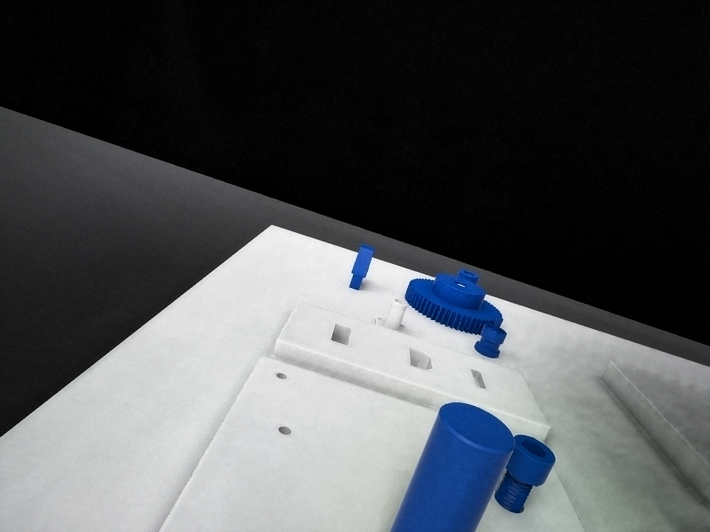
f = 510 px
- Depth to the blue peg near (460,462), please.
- The camera sees the blue peg near (460,462) at a depth of 9.6 cm.
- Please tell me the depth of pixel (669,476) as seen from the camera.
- Pixel (669,476) is at a depth of 21.2 cm.
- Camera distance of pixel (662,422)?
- Along the camera's viewing axis, pixel (662,422) is 23.6 cm out.
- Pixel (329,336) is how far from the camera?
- The range from the camera to pixel (329,336) is 22.0 cm.
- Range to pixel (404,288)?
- In camera coordinates, pixel (404,288) has a depth of 35.2 cm.
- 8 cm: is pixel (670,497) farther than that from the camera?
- Yes
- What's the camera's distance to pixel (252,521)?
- The image puts pixel (252,521) at a depth of 11.4 cm.
